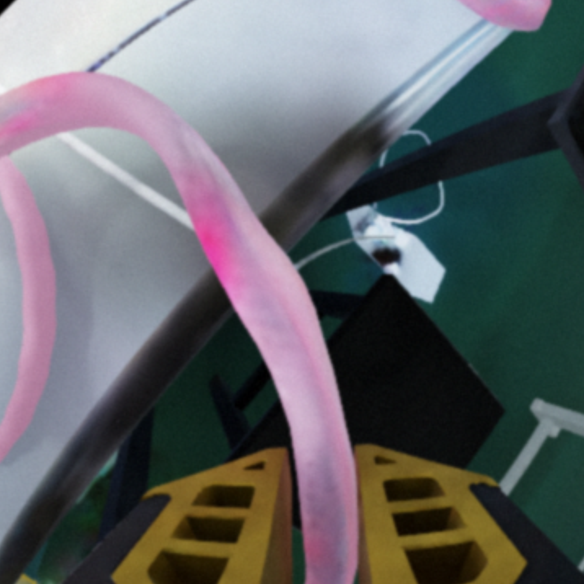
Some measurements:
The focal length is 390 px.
What is the depth separation between the point at (x=23, y=393) and the pink ring seen at (x=535, y=4), the farther of the two?
around 59 mm
So how far away from us is the thin white cord seen at (x=116, y=172) in this picture?
around 136 mm
What's the camera depth reading for the point at (x=30, y=126)?
around 73 mm
Which has the lower depth value, the point at (x=281, y=455) or the point at (x=447, y=573)?
the point at (x=447, y=573)
How far is the pink ring seen at (x=535, y=4) from the thin white cord seen at (x=116, y=172)?
around 269 mm
How long would a straight line from the point at (x=371, y=389) to the point at (x=30, y=126) be?
around 505 mm
